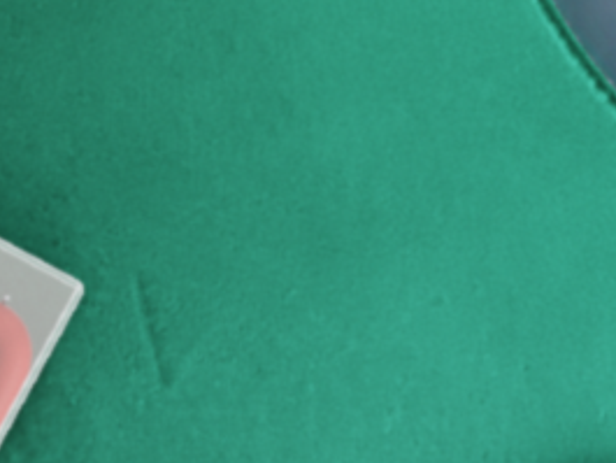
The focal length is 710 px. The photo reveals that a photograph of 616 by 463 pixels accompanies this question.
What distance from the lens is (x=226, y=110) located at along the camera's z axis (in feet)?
0.577

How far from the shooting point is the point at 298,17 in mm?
186

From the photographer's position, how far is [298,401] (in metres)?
0.166

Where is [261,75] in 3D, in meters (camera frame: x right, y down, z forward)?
(-0.013, -0.037, 0.180)

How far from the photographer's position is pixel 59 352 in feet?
0.503

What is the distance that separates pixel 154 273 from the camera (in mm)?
163

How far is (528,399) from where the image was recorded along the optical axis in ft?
0.592

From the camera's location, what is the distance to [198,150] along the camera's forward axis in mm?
172

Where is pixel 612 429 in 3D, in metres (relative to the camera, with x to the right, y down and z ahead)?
(0.067, 0.047, 0.184)

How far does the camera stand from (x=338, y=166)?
180 mm

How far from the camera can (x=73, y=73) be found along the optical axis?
0.168 metres

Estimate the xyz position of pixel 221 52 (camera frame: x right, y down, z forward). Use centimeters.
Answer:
(-2.2, -4.3, 17.9)
